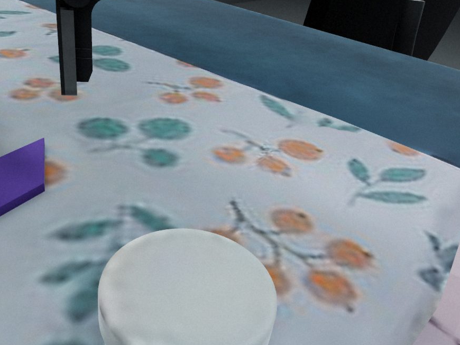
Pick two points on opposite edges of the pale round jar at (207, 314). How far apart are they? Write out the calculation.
Actual span: about 5.0 cm
Edges: (98, 314), (276, 314)
Span in the image = 276 - 98 = 178 px
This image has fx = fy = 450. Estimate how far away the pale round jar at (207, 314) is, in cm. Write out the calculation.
Depth = focal length * actual span / span in the image = 450 * 5.0 / 178 = 12.6 cm
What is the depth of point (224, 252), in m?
0.151
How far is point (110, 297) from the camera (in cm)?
12.9
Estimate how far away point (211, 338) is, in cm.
12.1
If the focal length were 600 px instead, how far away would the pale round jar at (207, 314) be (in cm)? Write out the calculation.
Depth = focal length * actual span / span in the image = 600 * 5.0 / 178 = 16.9 cm
